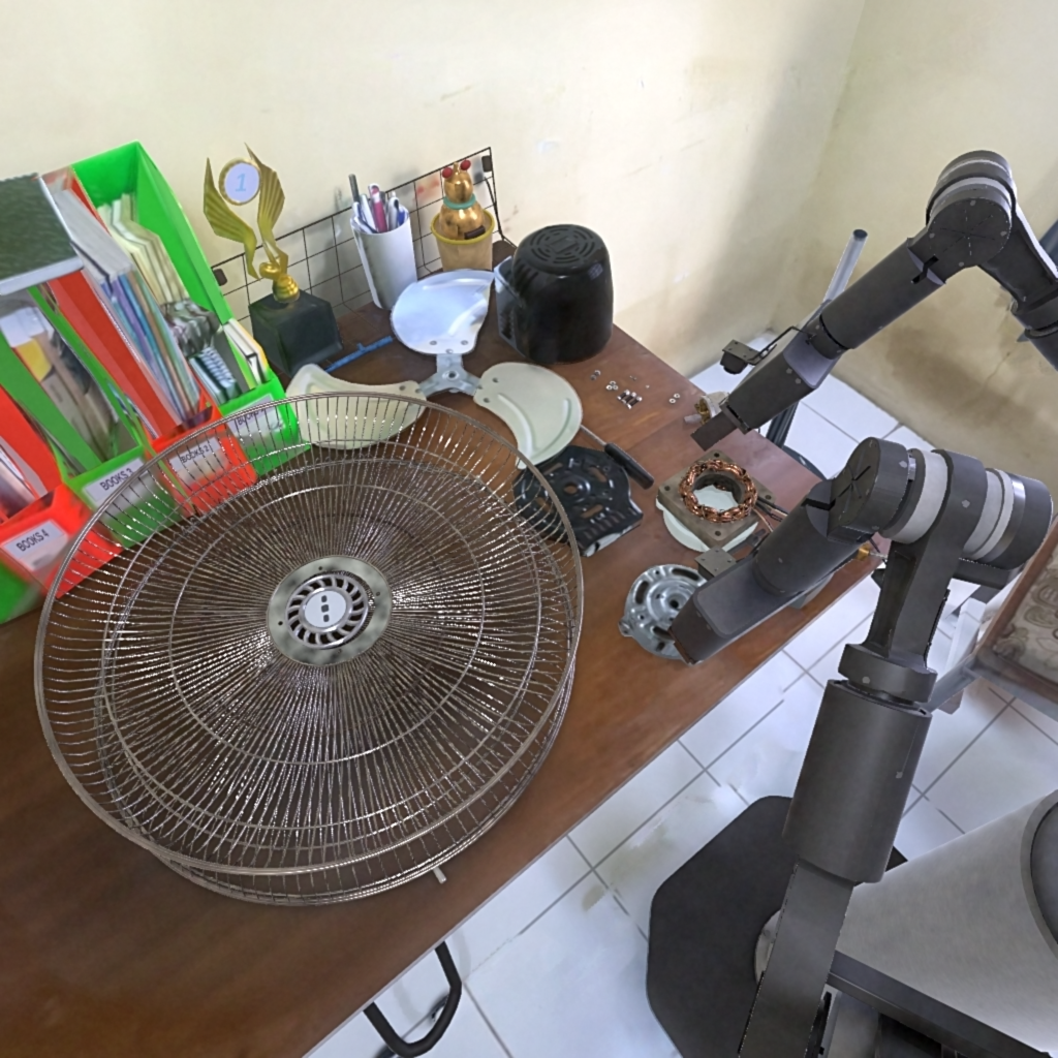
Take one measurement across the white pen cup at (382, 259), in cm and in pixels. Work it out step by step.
Real size ≈ 7.3 cm
Endpoints: (362, 263), (413, 253)
Size in pixels = √((413 - 362)² + (263 - 253)²) = 52 px
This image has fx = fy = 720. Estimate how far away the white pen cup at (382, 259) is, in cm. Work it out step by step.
Distance from the camera = focal length × real size / size in pixels = 720 × 7.3 / 52 = 101.1 cm
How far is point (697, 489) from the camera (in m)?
0.84
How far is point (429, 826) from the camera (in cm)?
55.5
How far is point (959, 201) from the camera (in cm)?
54.8
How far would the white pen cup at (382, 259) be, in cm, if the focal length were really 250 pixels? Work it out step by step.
Distance from the camera = focal length × real size / size in pixels = 250 × 7.3 / 52 = 35.1 cm
